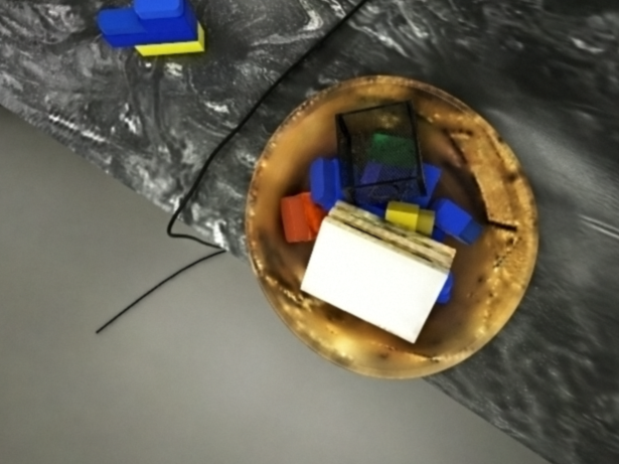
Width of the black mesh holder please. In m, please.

0.100 m.

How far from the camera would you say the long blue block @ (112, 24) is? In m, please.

0.795 m.

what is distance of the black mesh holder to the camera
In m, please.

0.785 m.

